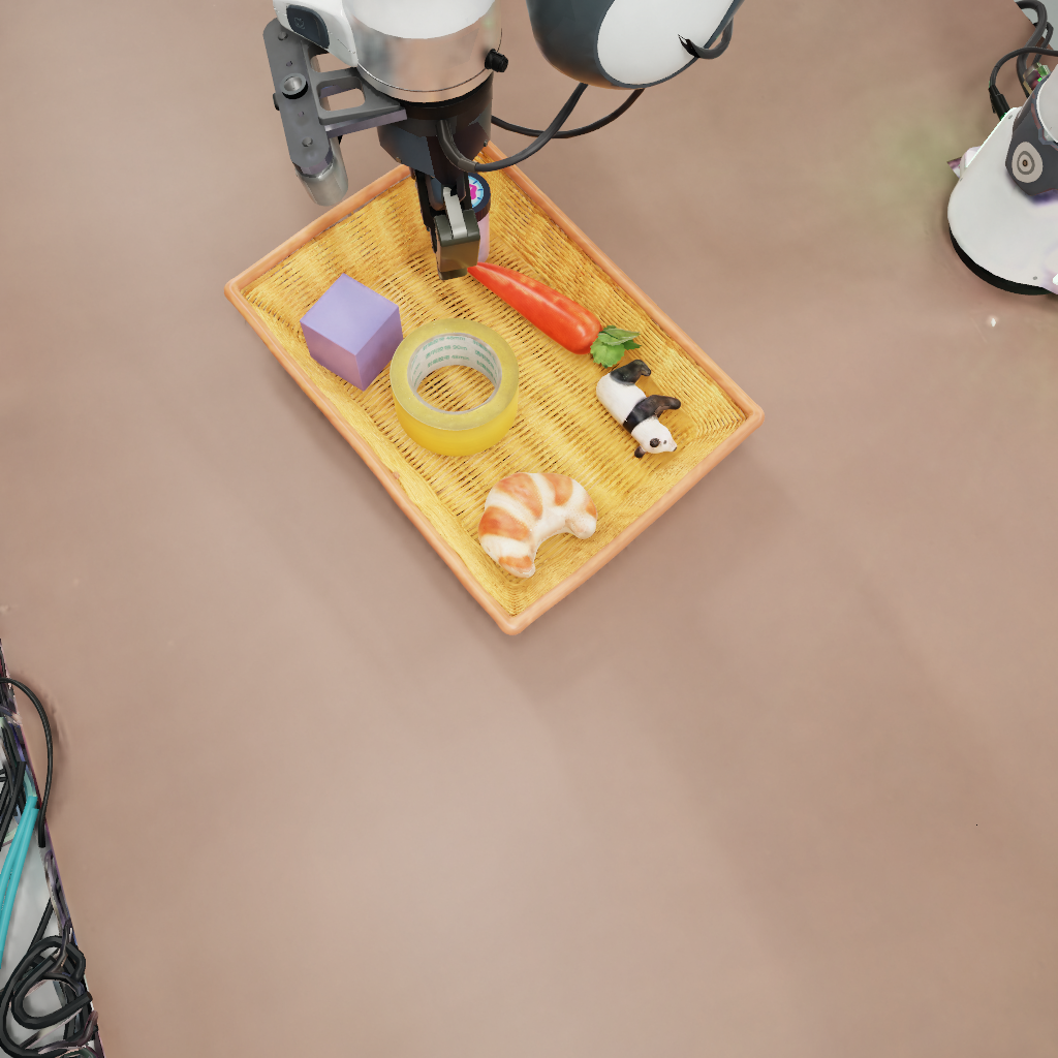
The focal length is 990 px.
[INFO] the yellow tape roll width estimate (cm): 10.7
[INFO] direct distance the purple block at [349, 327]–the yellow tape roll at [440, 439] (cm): 12.3
